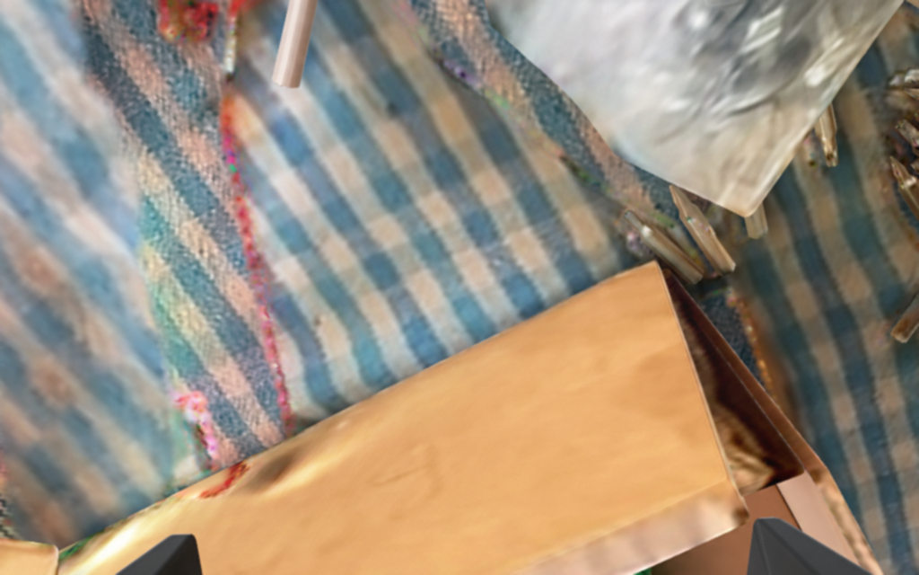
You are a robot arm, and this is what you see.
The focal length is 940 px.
In the left-right direction, point (173,512) is displaced from the claw by seven centimetres to the left.
With respect to the gripper tips, the lateral displacement of point (362,526) is two centimetres to the left.
The gripper's remaining advance to be level with point (173,512) is nine centimetres.
Projected onto the approach axis, the distance from the fingertips to point (430,386) comes to nine centimetres.
